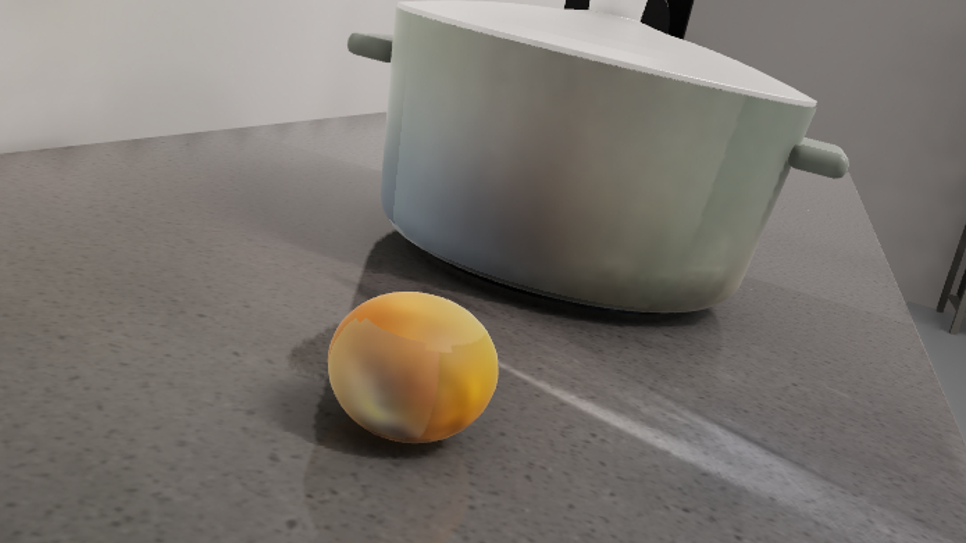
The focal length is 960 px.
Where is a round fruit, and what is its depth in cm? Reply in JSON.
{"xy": [442, 368], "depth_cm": 31.0}
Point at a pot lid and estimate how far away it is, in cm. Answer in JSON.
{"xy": [566, 34], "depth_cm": 48.4}
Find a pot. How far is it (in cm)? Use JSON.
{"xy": [648, 153], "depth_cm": 47.6}
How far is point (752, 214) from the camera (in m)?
0.528
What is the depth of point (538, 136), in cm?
47.8
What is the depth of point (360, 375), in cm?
31.1
